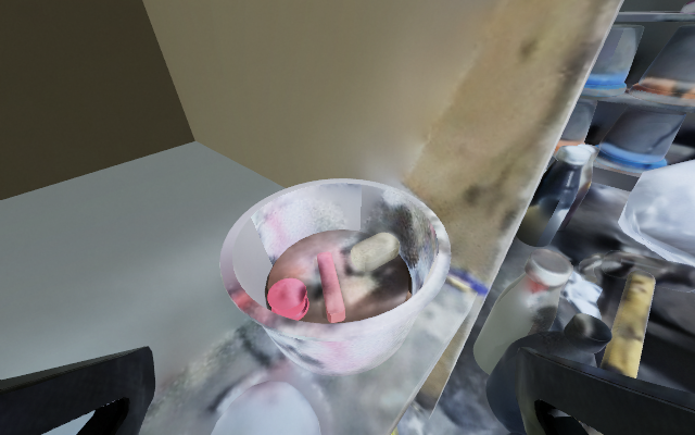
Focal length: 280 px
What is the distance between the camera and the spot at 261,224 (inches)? 5 in
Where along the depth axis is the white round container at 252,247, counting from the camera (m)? 0.13 m
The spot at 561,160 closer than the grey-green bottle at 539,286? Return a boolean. false
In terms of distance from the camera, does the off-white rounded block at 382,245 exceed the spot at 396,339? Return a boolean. true
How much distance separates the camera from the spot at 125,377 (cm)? 6 cm
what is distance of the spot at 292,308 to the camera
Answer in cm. 11 cm
